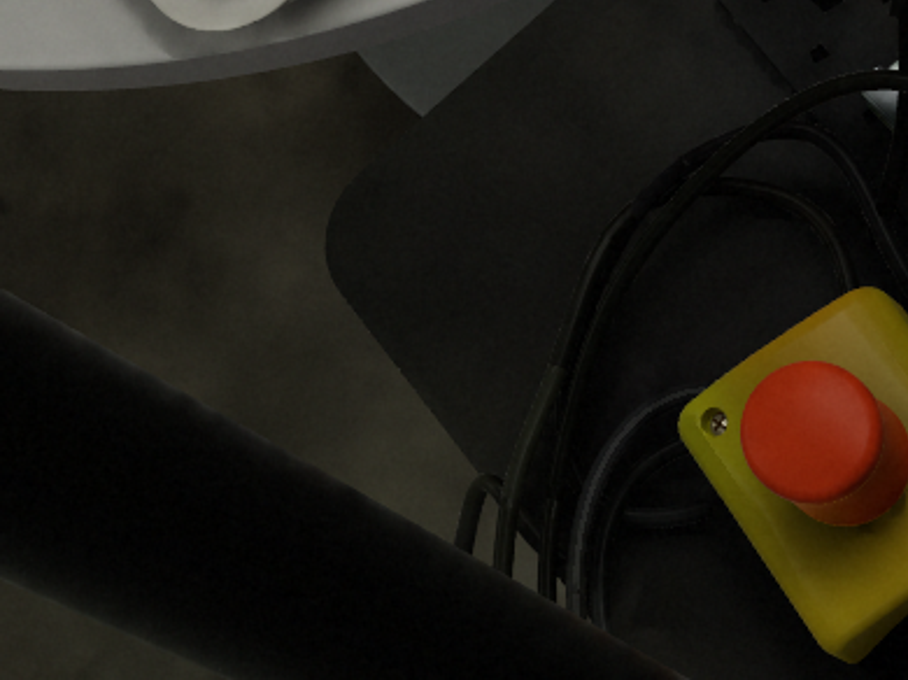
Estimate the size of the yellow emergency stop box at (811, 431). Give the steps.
True size ≈ 5.0 cm
Edge pixels: (761, 381), (889, 509)
Size in pixels = √((889 − 761)² + (509 − 381)²) = 181 px
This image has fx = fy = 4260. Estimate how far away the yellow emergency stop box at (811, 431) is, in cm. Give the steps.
Depth = focal length × true size / size in pixels = 4260 × 5.0 / 181 = 117.7 cm
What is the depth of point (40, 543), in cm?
47.8
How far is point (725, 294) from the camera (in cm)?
122.3
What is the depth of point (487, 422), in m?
1.237
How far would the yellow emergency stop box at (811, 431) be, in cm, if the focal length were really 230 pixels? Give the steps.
Depth = focal length × true size / size in pixels = 230 × 5.0 / 181 = 6.4 cm
